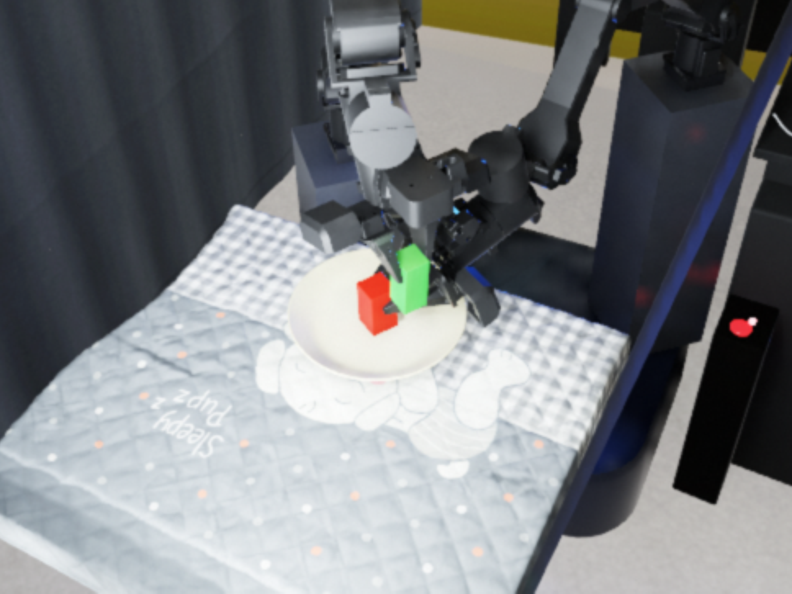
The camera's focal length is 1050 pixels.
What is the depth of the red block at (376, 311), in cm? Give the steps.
Actual size ≈ 6.5 cm
Edge pixels: (369, 276), (381, 332)
Size in pixels = √((381 - 369)² + (332 - 276)²) = 57 px
Depth = focal length · actual size / size in pixels = 1050 · 6.5 / 57 = 119.7 cm
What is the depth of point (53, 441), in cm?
109.7
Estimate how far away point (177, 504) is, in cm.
102.3
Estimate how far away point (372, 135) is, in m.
0.888
